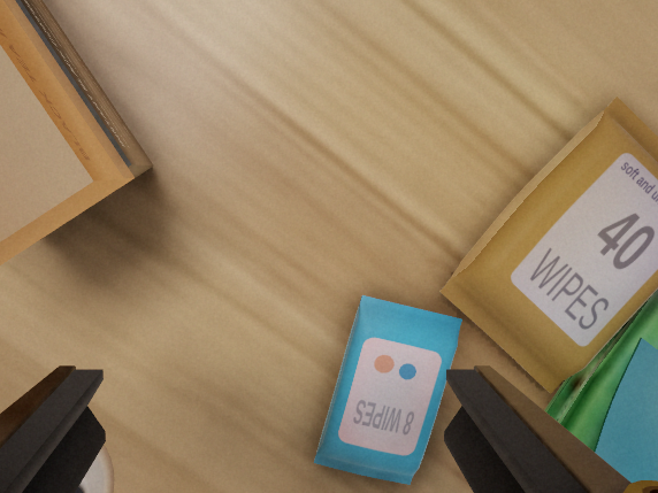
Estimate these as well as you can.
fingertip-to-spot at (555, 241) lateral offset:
right 134 millimetres
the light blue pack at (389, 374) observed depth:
333 millimetres
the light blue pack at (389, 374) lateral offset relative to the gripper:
right 56 millimetres
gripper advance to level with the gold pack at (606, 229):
131 millimetres
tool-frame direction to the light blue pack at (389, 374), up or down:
down
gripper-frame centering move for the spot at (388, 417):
right 56 millimetres and down 65 millimetres
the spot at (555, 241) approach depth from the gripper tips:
130 millimetres
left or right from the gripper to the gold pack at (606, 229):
right
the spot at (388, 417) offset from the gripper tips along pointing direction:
132 millimetres
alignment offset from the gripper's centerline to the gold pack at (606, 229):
right 159 millimetres and up 30 millimetres
